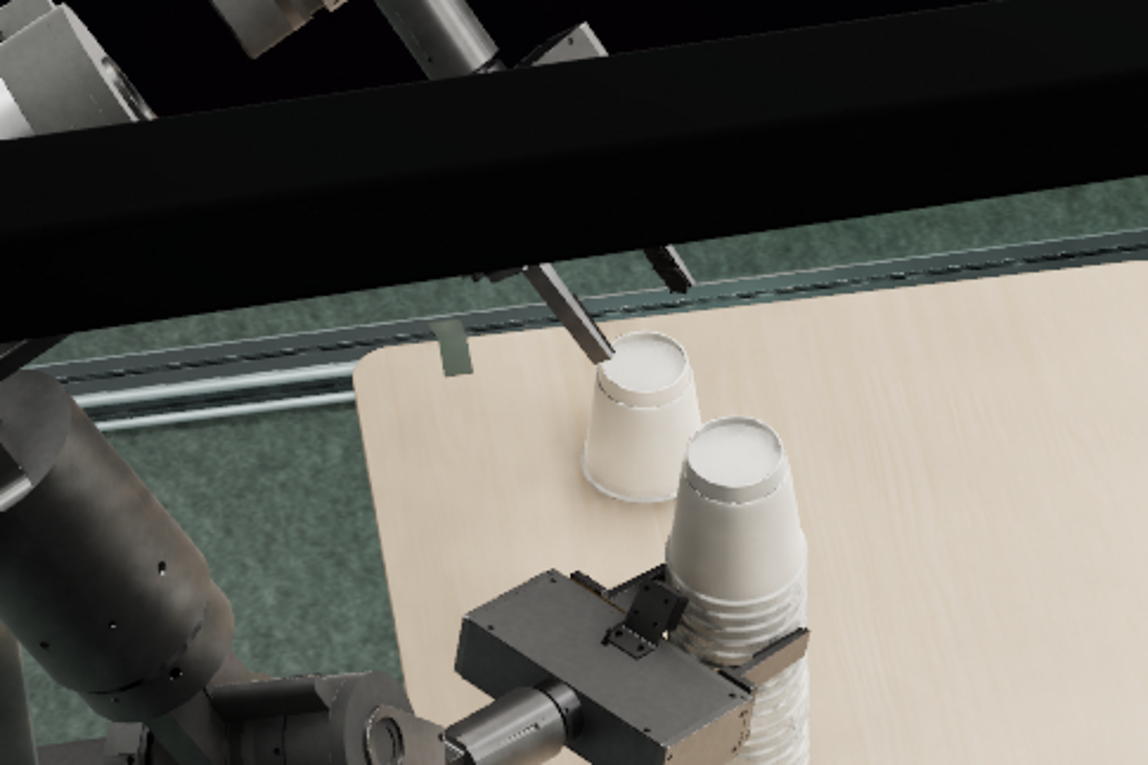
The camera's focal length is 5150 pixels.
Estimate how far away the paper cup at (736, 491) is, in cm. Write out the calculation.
Real size ≈ 11.6 cm
Edges: (736, 416), (736, 605)
Size in pixels = 605 − 416 = 189 px
Distance from the camera = focal length × real size / size in pixels = 5150 × 11.6 / 189 = 316.1 cm
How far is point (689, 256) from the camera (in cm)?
474.1
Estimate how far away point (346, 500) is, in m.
4.526
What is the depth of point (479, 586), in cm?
344.7
